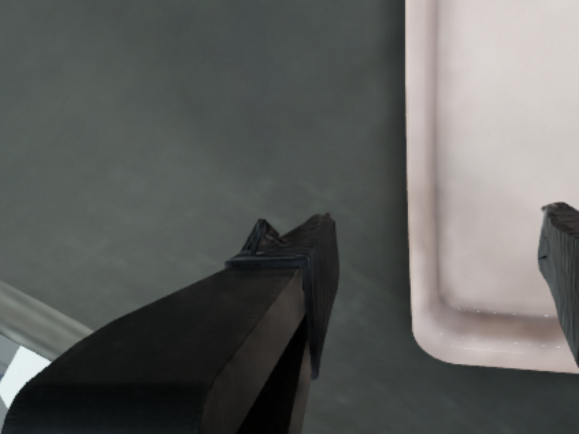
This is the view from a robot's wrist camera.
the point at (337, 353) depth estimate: 27.9 centimeters
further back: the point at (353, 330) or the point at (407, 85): the point at (353, 330)
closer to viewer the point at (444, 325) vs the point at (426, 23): the point at (426, 23)
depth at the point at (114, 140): 23.7 centimeters
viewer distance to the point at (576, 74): 20.3 centimeters
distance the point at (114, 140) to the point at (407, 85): 9.1 centimeters
